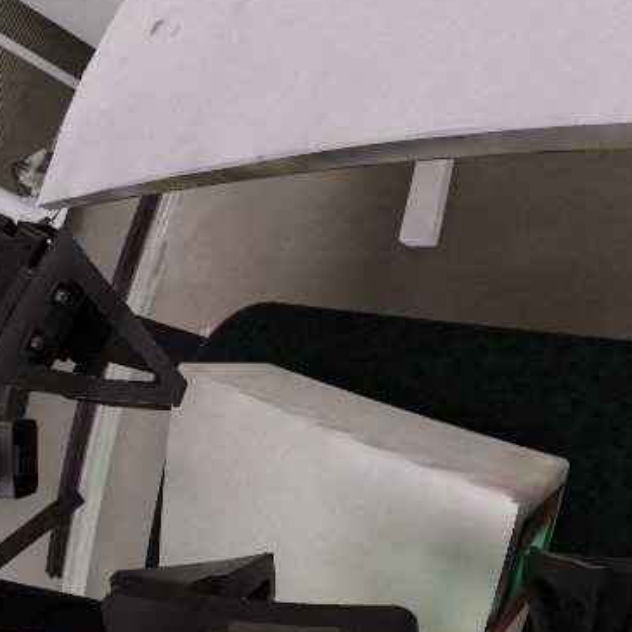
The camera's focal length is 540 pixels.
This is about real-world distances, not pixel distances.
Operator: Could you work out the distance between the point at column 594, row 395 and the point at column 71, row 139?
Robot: 522 mm
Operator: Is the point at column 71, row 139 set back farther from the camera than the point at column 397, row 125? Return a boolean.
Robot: True
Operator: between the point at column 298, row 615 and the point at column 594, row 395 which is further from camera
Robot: The point at column 594, row 395
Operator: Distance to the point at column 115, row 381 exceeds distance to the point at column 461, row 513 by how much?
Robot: 38 mm
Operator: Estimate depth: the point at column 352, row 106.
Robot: 236 mm
